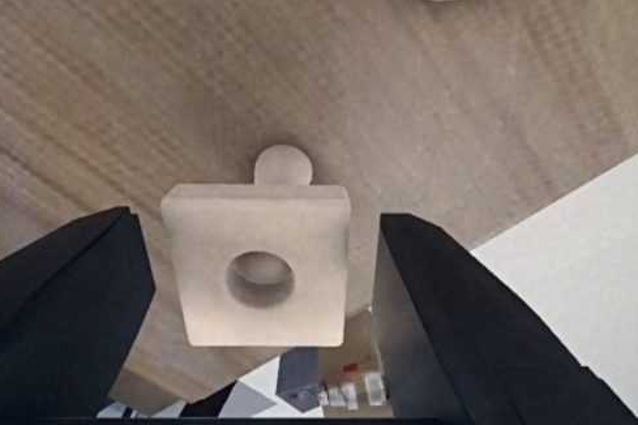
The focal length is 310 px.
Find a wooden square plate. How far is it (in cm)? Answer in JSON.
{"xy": [253, 222], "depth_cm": 7.1}
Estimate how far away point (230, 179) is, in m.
0.140
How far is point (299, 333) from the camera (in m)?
0.085
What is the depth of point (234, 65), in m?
0.117
